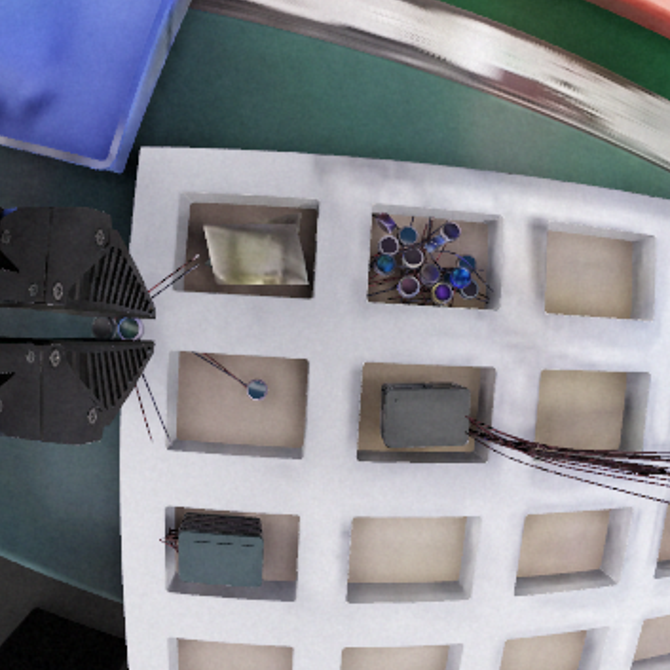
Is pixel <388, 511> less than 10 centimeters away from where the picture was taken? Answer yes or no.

no

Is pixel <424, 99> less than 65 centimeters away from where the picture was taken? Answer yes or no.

yes

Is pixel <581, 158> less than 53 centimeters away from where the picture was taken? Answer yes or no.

yes

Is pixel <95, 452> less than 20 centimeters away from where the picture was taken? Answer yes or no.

no

